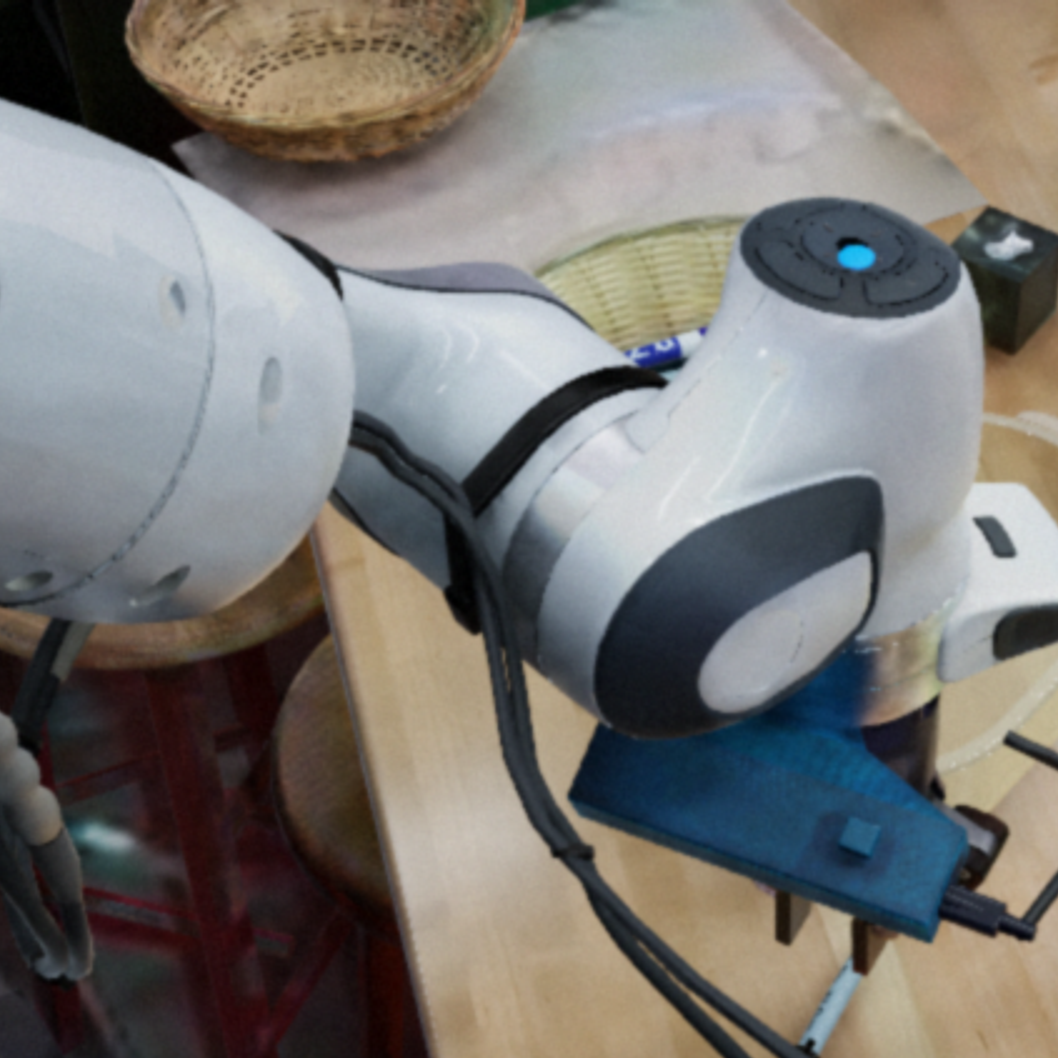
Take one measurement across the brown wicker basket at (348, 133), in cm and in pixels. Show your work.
Physical size ≈ 18.7 cm
Edge pixels: (148, 82), (489, 82)
Size in the image = 489 - 148 = 341 px
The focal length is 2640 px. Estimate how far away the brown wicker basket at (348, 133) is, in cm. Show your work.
Distance from the camera = focal length · physical size / size in the image = 2640 · 18.7 / 341 = 144.8 cm
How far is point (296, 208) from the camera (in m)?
1.48
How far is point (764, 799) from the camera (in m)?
0.89
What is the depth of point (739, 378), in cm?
78.8
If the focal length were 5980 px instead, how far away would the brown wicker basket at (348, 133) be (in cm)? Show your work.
Distance from the camera = focal length · physical size / size in the image = 5980 · 18.7 / 341 = 327.9 cm
